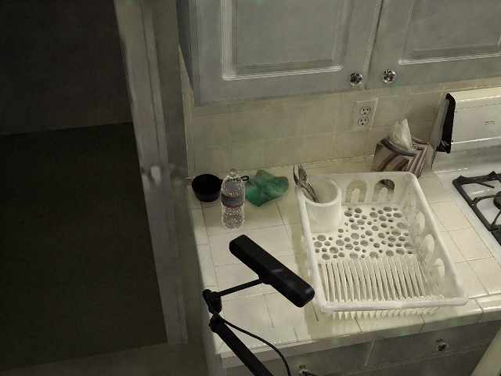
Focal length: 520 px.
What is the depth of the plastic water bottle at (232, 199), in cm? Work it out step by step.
Physical span ≈ 6.2 cm
Edge pixels: (221, 199), (245, 199)
Span in the image = 245 - 221 = 24 px
Distance from the camera = focal length · physical span / span in the image = 520 · 6.2 / 24 = 134.3 cm
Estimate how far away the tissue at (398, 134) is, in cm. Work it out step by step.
Physical span ≈ 8.0 cm
Edge pixels: (396, 122), (402, 148)
Span in the image = √((402 - 396)² + (148 - 122)²) = 27 px
Distance from the camera = focal length · physical span / span in the image = 520 · 8.0 / 27 = 154.1 cm
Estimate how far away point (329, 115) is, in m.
1.57
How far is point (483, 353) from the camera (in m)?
1.49
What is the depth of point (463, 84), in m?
1.60
